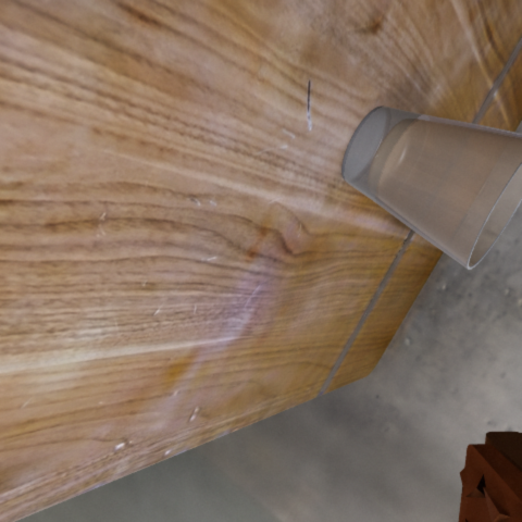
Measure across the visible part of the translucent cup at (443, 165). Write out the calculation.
Real size: about 12.7 cm
Edge pixels: (368, 112), (513, 214)
Apparent size = sqrt((513 - 368)^2 + (214 - 112)^2) = 177 px
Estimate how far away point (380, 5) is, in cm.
36.0
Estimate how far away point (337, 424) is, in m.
0.942
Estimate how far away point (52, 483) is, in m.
0.351
